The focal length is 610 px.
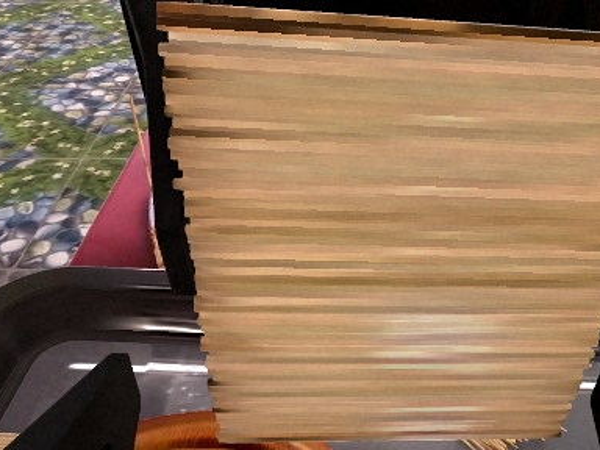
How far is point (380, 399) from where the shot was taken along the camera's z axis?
110 millimetres

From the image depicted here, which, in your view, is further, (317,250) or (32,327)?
(32,327)

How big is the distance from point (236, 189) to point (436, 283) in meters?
0.034

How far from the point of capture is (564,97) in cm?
7.3

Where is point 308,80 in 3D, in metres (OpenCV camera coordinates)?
(0.001, -0.017, 0.073)

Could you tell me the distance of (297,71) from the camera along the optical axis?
7.2 centimetres

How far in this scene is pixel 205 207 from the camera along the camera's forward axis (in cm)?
8.4

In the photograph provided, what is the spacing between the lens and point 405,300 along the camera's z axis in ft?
0.312

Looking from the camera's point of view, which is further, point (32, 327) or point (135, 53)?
point (32, 327)

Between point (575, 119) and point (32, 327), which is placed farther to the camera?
point (32, 327)

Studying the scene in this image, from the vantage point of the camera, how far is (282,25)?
0.069 metres

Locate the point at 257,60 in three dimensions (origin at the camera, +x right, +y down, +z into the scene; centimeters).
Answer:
(-0.5, -1.9, 7.2)

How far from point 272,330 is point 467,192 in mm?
39

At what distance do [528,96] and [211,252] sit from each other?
1.90 inches

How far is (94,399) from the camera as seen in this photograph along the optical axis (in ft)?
0.308

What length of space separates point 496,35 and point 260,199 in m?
0.036

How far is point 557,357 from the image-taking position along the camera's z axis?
0.103 m
